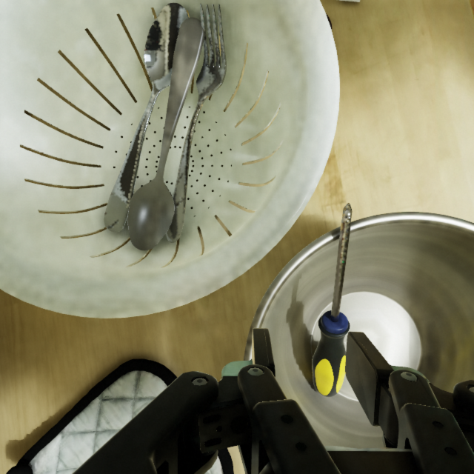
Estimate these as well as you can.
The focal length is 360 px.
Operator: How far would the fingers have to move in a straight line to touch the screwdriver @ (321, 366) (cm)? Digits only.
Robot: 14.9
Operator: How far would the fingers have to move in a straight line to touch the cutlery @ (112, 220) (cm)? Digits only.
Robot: 22.4
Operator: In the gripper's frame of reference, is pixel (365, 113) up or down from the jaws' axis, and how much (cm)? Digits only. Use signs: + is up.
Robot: 14.1
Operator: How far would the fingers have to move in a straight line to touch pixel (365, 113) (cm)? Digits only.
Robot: 27.9
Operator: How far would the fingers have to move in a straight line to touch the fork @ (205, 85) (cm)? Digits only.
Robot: 22.9
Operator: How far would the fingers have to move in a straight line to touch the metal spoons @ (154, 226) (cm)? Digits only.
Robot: 20.2
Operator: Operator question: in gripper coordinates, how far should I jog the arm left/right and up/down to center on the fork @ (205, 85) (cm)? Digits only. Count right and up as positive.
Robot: [-6.0, 15.3]
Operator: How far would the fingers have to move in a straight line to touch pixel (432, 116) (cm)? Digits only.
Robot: 30.1
